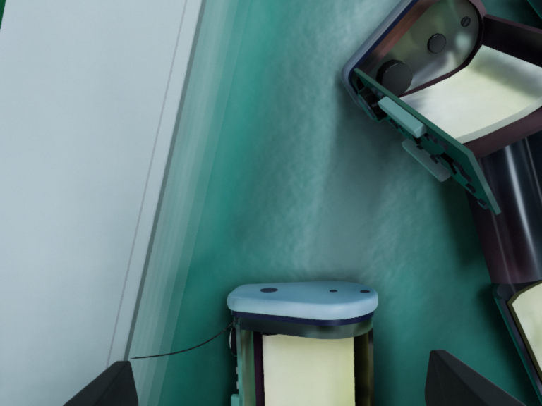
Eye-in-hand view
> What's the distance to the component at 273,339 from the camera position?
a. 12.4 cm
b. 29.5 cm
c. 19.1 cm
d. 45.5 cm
a. 12.4 cm
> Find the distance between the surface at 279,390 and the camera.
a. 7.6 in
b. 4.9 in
b. 4.9 in
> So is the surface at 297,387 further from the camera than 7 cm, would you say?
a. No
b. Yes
b. Yes
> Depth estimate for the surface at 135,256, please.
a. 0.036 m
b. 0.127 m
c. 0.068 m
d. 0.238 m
b. 0.127 m
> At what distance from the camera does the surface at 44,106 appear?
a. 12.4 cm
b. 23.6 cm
a. 12.4 cm
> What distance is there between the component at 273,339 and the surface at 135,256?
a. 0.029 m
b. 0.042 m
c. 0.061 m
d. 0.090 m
b. 0.042 m
